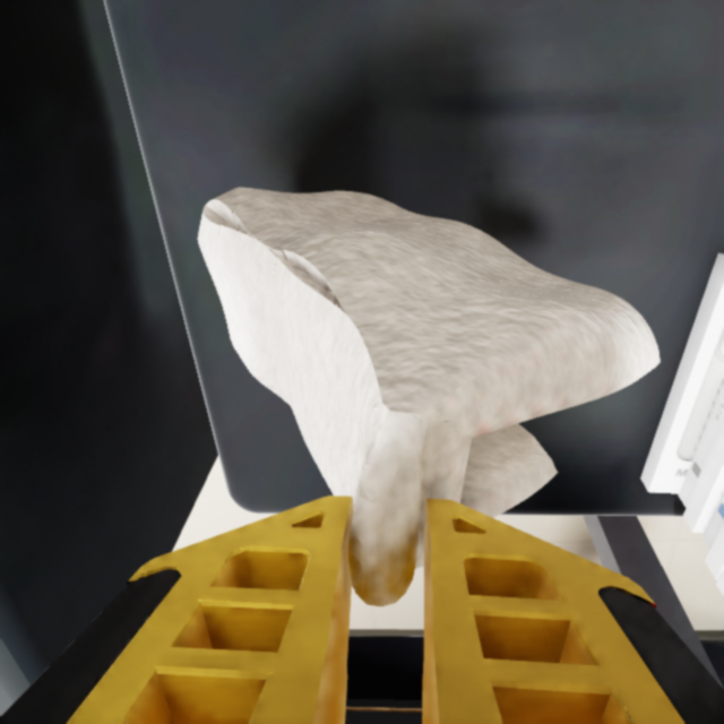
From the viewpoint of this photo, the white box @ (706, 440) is 0.35 m away.
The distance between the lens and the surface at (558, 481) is 0.40 m.
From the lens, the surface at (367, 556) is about 0.08 m away.
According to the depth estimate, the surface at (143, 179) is 0.33 m from the camera.
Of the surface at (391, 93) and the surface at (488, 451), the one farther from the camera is the surface at (391, 93).
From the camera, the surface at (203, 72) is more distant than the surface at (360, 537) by 0.21 m.
